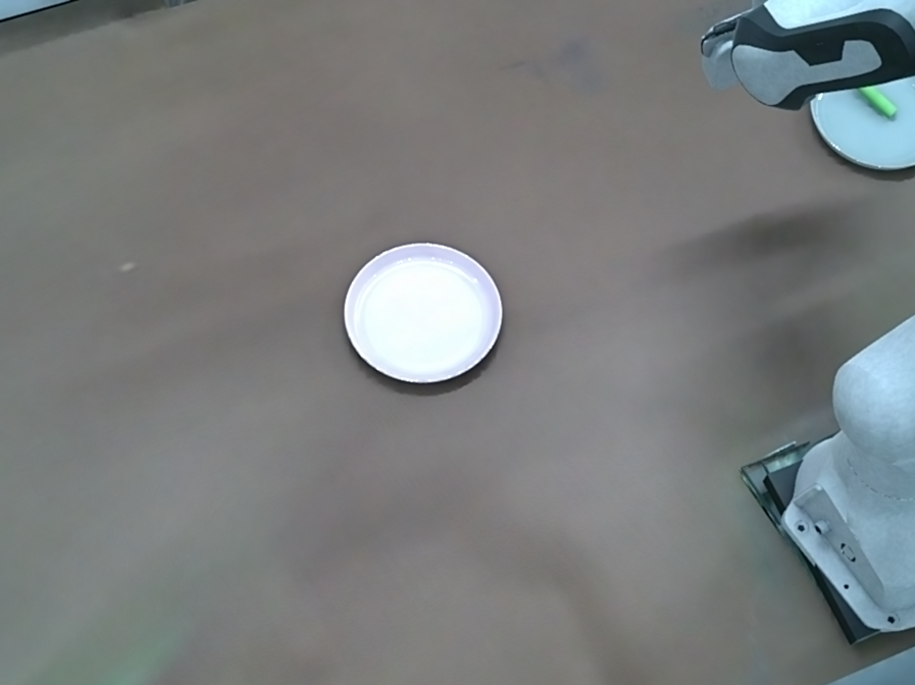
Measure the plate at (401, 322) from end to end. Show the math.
True size ≈ 18.5 cm
Endpoints: (344, 312), (501, 312)
Size in pixels = 501 - 344 = 157 px
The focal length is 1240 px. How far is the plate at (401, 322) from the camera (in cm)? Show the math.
Distance from the camera = focal length * true size / size in pixels = 1240 * 18.5 / 157 = 146.1 cm
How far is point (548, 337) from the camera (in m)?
1.48
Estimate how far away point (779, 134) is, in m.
1.62
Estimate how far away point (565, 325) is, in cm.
148.5
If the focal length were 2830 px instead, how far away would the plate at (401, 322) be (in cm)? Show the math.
Distance from the camera = focal length * true size / size in pixels = 2830 * 18.5 / 157 = 333.5 cm
